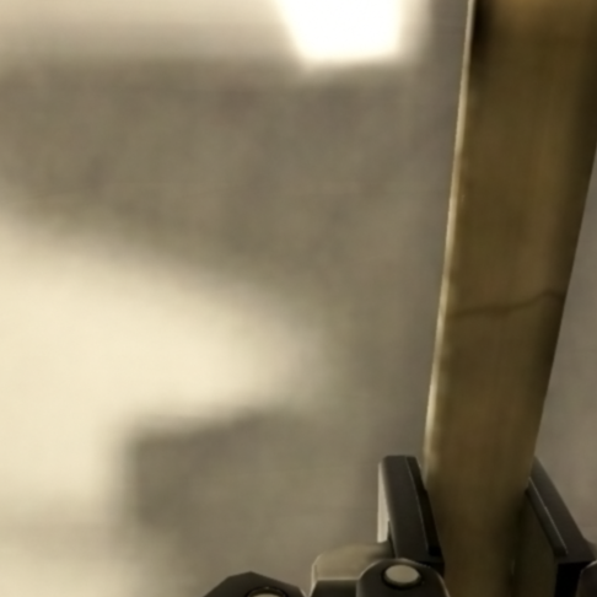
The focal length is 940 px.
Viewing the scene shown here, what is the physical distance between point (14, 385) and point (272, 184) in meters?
0.074

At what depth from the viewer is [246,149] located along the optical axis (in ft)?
0.654

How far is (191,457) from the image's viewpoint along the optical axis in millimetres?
217

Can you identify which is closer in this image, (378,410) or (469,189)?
(469,189)

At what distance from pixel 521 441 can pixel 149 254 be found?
3.71 inches

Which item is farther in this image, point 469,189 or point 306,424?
point 306,424

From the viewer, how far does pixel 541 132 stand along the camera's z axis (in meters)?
0.135

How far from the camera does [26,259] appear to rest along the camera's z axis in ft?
0.676

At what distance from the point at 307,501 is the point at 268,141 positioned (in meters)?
0.083

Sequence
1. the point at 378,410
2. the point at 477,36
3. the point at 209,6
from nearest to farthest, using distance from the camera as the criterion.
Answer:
the point at 477,36
the point at 209,6
the point at 378,410

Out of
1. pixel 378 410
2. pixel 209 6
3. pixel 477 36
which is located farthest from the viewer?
pixel 378 410

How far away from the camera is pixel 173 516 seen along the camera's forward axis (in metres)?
0.221

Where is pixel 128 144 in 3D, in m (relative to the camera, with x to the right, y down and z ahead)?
(-0.036, -0.032, 0.200)

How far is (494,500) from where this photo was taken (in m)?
0.152

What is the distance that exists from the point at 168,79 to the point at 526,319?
95 millimetres

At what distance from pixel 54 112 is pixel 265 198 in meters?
0.047

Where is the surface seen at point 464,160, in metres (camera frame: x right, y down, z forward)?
(0.024, -0.020, 0.136)

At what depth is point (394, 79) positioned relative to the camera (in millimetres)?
195

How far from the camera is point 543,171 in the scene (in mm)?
136

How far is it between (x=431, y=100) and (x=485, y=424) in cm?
7.8

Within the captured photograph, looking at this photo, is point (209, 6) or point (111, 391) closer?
point (209, 6)

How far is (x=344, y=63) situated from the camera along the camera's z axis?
19.5 cm

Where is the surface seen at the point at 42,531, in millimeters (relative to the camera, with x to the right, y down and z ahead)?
(-60, 55, 222)
